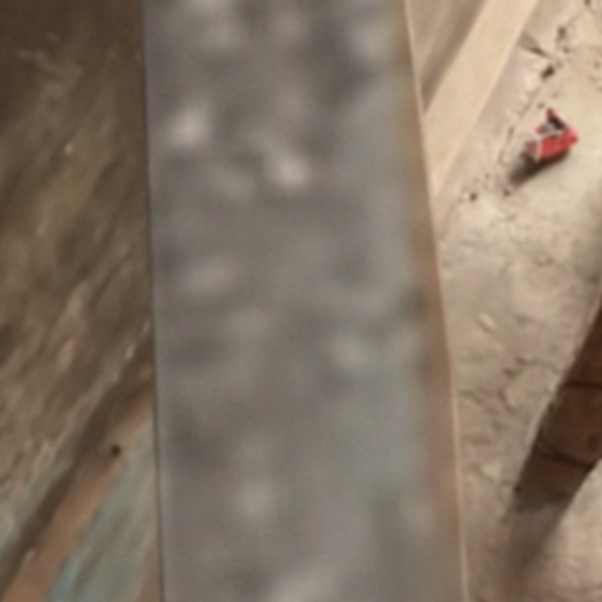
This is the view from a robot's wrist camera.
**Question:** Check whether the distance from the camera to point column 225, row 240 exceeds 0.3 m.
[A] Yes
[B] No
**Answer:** [B] No

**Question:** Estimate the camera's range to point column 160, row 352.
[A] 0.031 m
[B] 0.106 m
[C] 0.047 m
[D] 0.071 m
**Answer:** [B] 0.106 m

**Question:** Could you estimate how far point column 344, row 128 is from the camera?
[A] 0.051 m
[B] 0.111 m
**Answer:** [B] 0.111 m

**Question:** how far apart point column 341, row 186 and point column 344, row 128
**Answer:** 0.005 m

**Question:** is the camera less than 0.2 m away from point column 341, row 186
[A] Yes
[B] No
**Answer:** [A] Yes

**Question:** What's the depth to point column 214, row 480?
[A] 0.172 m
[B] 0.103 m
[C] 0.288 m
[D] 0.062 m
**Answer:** [B] 0.103 m

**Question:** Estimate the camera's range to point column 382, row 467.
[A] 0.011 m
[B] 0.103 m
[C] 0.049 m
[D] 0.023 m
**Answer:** [B] 0.103 m

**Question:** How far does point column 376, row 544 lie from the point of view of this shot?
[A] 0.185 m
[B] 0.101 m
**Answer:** [B] 0.101 m

